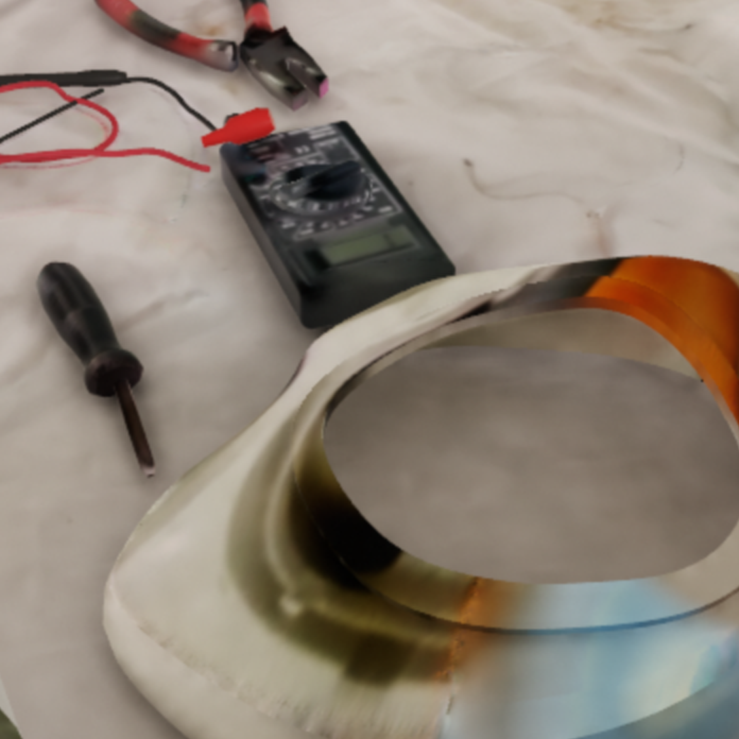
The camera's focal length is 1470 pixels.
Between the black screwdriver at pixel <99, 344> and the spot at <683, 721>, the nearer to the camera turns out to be the spot at <683, 721>.
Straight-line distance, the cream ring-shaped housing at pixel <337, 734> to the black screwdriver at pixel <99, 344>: 24.4 cm.
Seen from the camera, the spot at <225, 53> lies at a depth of 80.5 cm.
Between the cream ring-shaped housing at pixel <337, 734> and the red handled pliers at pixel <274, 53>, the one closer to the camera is the cream ring-shaped housing.
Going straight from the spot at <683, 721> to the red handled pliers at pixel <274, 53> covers 48.4 cm.
